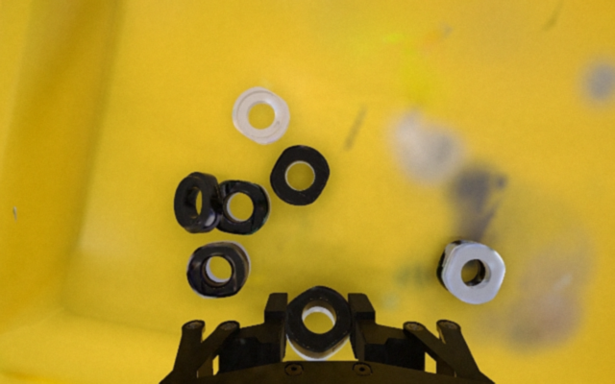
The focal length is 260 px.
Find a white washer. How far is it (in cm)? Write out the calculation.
Location: (242, 109)
Edges: (236, 100), (286, 130)
Size in pixels = √((286 − 236)² + (130 − 100)²) = 58 px
Real size ≈ 2.7 cm
Depth = focal length × real size / size in pixels = 260 × 2.7 / 58 = 12.1 cm
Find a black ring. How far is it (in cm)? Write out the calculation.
Location: (207, 181)
Edges: (198, 172), (198, 233)
Size in pixels = 233 − 172 = 61 px
Real size ≈ 2.7 cm
Depth = focal length × real size / size in pixels = 260 × 2.7 / 61 = 11.5 cm
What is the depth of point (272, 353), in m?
0.084
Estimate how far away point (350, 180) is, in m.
0.129
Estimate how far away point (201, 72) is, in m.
0.129
